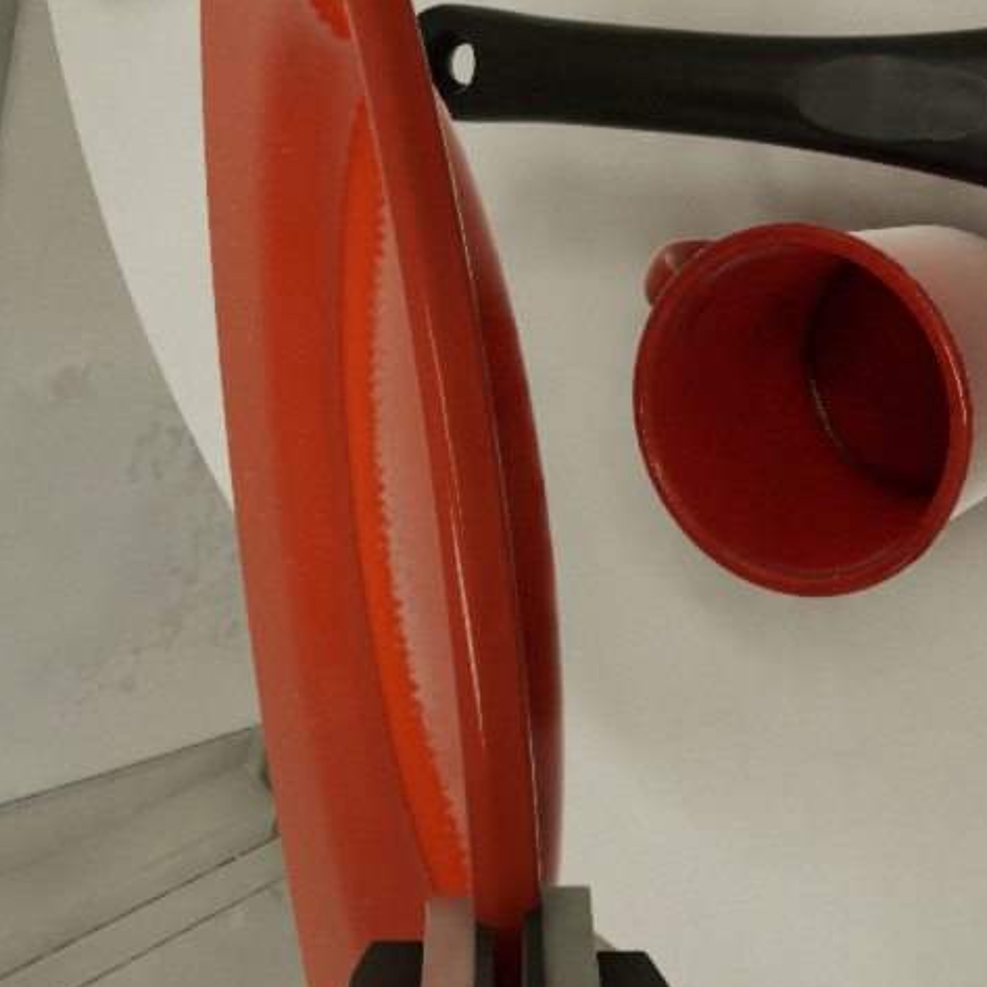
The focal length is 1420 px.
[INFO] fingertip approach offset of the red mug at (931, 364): 27 centimeters
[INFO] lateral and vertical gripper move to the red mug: right: 12 centimeters, then up: 1 centimeter
